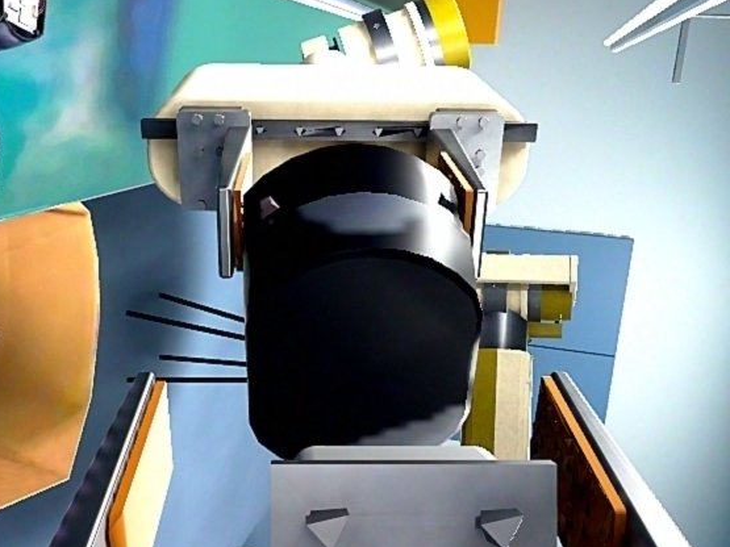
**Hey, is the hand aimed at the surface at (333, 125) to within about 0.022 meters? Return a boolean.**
false

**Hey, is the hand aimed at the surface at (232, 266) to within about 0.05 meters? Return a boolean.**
true

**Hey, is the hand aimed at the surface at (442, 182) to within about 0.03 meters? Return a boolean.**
false

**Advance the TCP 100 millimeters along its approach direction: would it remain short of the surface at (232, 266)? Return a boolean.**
false

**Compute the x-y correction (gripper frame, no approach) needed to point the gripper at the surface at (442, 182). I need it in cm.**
Shift 2.8 centimeters to the right and 4.1 centimeters up.

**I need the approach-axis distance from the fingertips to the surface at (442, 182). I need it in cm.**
6.1 centimeters from the fingertips.

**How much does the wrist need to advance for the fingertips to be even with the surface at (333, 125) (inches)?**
5.6 inches or so.

